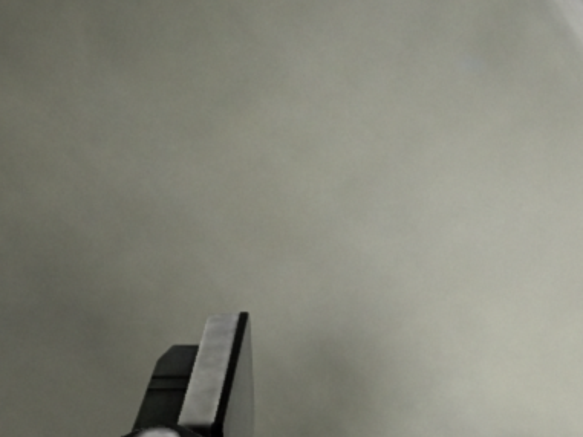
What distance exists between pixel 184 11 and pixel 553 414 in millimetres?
179

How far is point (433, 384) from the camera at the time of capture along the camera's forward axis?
32.5cm

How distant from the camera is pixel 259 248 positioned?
324 mm

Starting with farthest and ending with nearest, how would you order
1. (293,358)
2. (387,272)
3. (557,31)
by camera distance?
(293,358)
(387,272)
(557,31)

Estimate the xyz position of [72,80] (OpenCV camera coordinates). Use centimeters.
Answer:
(-7.2, -4.5, 31.9)

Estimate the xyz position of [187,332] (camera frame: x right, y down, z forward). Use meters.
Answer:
(-0.038, 0.042, 0.349)

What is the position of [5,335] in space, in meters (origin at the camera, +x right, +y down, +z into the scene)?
(-0.113, 0.046, 0.378)

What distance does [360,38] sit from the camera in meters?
0.282

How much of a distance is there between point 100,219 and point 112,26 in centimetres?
7.0

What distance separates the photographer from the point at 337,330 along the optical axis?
328mm

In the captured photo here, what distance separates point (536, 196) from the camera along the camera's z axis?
285 millimetres

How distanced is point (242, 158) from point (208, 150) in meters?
0.012

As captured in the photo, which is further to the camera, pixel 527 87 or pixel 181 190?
pixel 181 190

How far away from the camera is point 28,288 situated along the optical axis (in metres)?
0.364

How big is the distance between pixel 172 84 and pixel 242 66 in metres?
0.026

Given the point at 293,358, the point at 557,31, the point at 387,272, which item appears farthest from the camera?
the point at 293,358

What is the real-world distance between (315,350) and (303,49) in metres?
0.108

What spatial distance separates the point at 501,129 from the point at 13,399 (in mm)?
233

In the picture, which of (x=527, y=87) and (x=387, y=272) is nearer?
(x=527, y=87)

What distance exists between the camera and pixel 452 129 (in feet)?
0.933

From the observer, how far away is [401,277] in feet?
1.020

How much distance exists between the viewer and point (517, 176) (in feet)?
0.931
